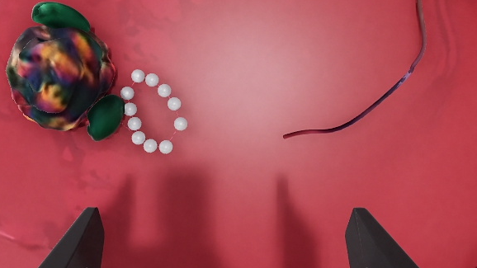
How far forward, along the gripper's axis, is the fabric rose located at (49, 94) from the tips of the jaws (cm)? Answer in JSON.
Answer: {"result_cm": 7.4}
In this image, is the spot at pixel (115, 249) less than 5 cm from the tips of the fingers? Answer in JSON.
Answer: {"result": false}
How far is the spot at pixel (19, 155) from where the picture was taken (cm)? Answer in JSON.
Answer: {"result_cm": 21.2}
Figure out the distance from the fingertips to the spot at pixel (460, 104). [cm] Answer in JSON.
Answer: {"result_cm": 15.8}
teleop check: sideways distance from claw to the fabric rose located at (49, 94) (cm)? Answer in JSON. Positive means right.
Answer: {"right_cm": -7.7}
Does the spot at pixel (19, 155) appear on the left or right relative to the tool tip? Answer in JSON.
Answer: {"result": "left"}
